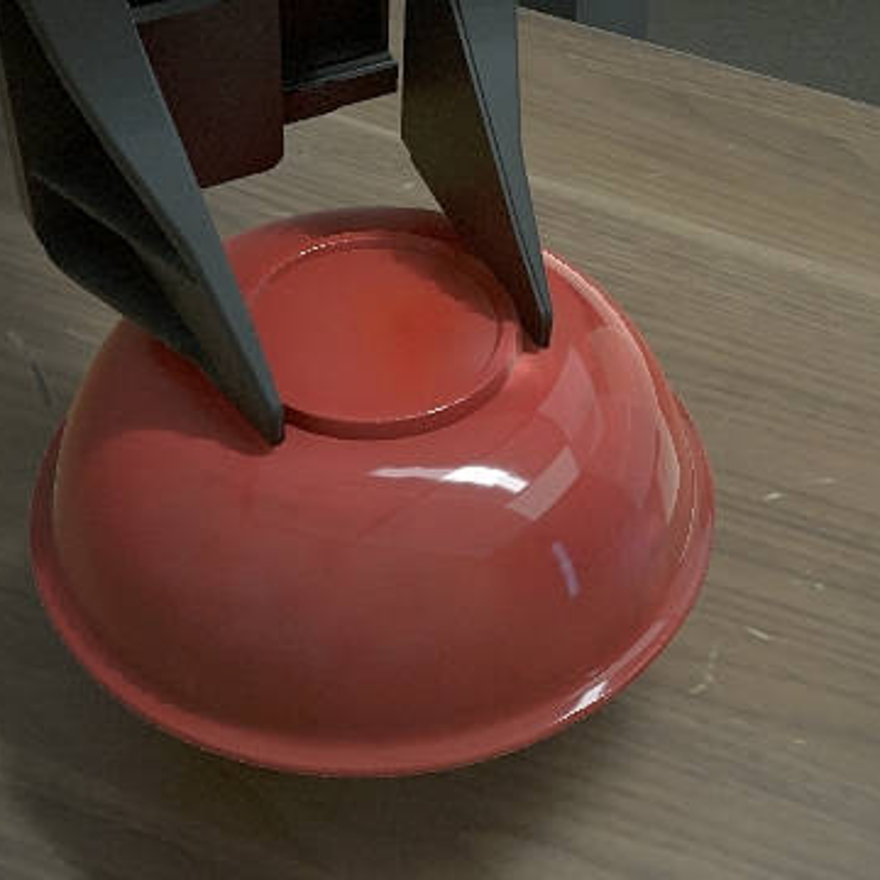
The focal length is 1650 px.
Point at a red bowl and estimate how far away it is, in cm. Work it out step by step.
Position in the image: (223, 563)
Endpoints: (117, 701), (621, 310)
Size in the image = sqrt((621 - 117)^2 + (701 - 310)^2) = 638 px
True size ≈ 14.1 cm
Distance = focal length * true size / size in the image = 1650 * 14.1 / 638 = 36.5 cm
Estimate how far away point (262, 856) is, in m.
0.383
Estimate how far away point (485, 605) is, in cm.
33.7
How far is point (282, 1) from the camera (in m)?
0.385
